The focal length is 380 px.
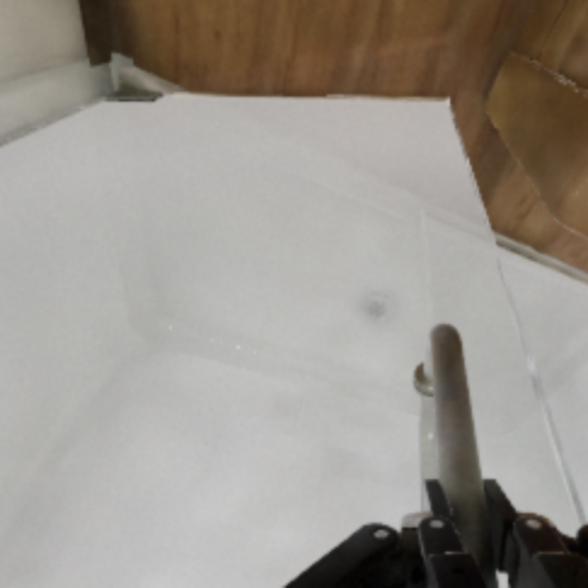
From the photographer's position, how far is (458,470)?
0.126 m

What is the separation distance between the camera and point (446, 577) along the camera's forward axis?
0.212 ft

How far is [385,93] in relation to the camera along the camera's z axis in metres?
1.068

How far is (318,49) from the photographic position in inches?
42.42

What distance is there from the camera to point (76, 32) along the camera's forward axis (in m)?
1.069

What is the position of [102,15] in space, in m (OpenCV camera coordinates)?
(-0.320, -0.488, 1.137)

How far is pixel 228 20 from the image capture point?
1.111 m

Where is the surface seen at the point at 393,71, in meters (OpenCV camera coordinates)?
(0.277, -0.459, 1.045)

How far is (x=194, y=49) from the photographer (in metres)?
1.159

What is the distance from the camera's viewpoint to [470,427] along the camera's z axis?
145mm

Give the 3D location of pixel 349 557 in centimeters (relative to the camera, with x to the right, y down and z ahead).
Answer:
(1.5, 7.2, 8.3)

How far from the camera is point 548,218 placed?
1063 mm
